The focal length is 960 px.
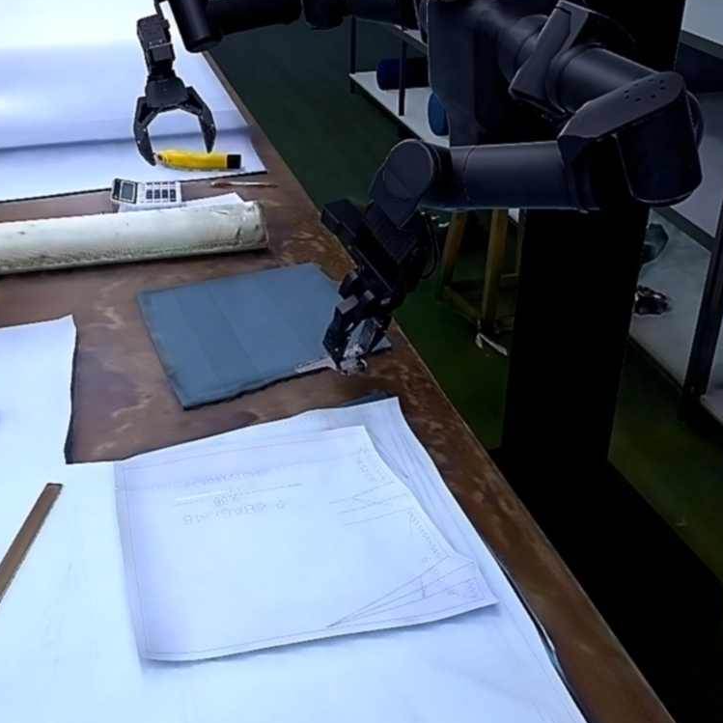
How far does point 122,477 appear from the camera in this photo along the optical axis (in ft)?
3.982

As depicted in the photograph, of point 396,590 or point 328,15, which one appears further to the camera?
point 328,15

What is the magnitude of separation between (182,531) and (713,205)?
2.144m

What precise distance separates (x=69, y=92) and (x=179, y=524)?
1.900 m

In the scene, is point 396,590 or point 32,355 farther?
point 32,355

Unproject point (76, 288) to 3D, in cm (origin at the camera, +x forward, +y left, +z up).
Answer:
(172.2, 51.8, 13.3)

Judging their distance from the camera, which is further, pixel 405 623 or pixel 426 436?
pixel 426 436

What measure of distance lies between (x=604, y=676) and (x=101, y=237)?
1.182 m

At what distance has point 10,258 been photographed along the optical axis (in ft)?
5.632

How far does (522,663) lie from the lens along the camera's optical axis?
0.992 meters

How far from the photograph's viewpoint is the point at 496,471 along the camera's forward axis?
50.31 inches

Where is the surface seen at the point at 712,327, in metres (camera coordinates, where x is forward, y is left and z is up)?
(2.627, -0.940, 0.092)

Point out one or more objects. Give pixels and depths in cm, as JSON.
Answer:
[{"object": "long white roll", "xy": [83, 245], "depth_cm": 174.5}]

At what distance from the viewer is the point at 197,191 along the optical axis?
84.77 inches

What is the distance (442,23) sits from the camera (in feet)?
4.817

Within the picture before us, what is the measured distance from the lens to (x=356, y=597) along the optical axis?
41.75 inches

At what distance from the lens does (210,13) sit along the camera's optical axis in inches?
68.48

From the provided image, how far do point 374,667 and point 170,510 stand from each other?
0.343 m
